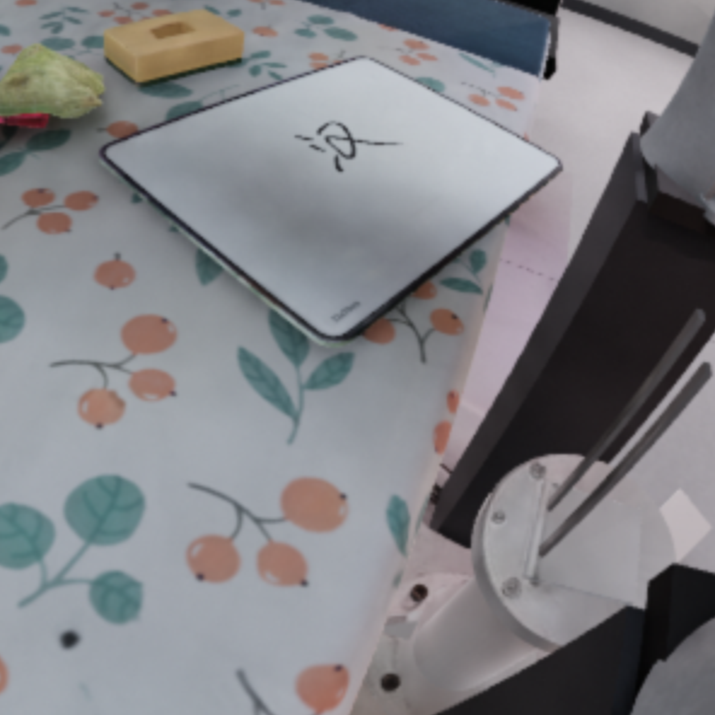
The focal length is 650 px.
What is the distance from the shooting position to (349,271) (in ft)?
1.220

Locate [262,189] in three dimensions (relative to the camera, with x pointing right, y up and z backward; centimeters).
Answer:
(-6.3, 10.9, -40.7)

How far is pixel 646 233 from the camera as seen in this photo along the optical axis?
0.525 metres

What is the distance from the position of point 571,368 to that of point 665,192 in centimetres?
23.7

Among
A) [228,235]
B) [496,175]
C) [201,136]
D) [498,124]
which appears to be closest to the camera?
[228,235]

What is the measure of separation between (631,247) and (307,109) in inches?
12.24

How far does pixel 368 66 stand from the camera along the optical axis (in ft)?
1.834

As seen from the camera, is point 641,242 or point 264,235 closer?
point 264,235

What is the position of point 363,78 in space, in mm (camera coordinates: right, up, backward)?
(6, 249, -540)

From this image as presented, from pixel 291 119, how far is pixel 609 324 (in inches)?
14.43

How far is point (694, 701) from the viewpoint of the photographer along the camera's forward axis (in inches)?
7.65

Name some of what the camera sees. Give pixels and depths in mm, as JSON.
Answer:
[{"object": "yellow sponge", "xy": [189, 47], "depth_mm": 475}, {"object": "whiteboard", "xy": [399, 184], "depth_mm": 439}]

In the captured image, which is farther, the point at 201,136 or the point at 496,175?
the point at 496,175

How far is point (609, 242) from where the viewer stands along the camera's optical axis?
560mm

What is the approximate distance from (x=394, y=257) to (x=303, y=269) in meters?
0.059

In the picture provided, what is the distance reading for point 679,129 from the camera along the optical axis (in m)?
0.482

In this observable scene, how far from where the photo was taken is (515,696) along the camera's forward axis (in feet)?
1.156

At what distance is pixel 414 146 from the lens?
0.477m
